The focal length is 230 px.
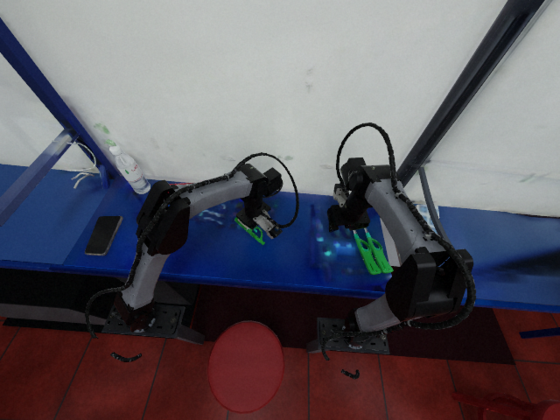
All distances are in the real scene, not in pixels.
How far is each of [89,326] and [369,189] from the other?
0.785 m

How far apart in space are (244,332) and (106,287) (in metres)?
0.665

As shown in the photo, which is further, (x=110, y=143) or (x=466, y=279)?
(x=110, y=143)

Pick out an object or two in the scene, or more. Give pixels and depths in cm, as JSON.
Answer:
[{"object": "black smartphone", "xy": [107, 233], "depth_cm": 80.9}, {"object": "stool", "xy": [245, 379], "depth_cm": 85.3}, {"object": "clear water bottle", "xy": [132, 172], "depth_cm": 82.7}, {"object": "green lighter", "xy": [383, 262], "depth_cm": 81.0}]

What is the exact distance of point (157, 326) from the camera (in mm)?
661

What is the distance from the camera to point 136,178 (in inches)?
33.61

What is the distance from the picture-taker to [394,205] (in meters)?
0.421

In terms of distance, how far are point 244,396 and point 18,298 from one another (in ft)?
3.010

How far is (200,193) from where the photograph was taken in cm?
47.9

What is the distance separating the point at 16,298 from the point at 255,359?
0.929 metres

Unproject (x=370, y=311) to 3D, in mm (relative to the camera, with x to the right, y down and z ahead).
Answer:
(204, 228, 519)

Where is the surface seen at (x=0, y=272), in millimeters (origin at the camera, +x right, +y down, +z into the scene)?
(-1105, 247, 911)

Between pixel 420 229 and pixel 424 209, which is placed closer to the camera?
pixel 420 229

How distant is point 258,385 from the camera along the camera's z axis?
0.846 metres

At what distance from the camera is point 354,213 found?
0.592m

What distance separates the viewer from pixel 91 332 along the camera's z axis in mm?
611

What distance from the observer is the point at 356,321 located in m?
0.579

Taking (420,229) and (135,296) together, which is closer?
(420,229)
